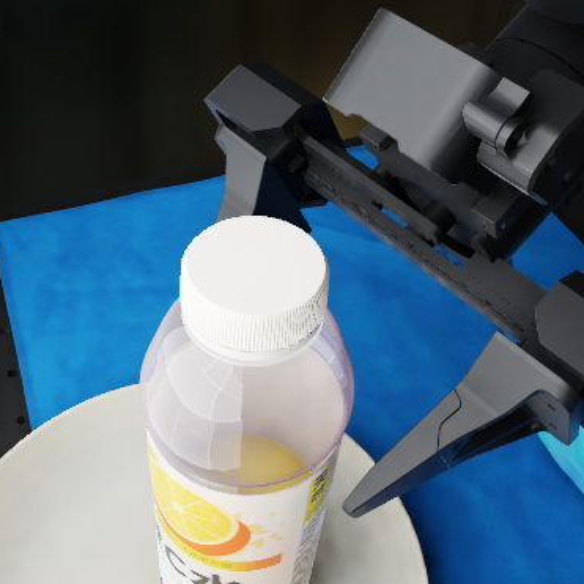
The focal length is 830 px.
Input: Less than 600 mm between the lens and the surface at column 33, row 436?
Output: Yes
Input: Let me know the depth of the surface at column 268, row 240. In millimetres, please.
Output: 229
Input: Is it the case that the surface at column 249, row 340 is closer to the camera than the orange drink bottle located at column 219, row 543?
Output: Yes
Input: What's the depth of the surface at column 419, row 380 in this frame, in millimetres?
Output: 449
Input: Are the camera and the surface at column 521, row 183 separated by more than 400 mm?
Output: No
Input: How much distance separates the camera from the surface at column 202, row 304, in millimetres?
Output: 213
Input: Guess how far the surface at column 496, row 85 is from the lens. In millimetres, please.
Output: 212
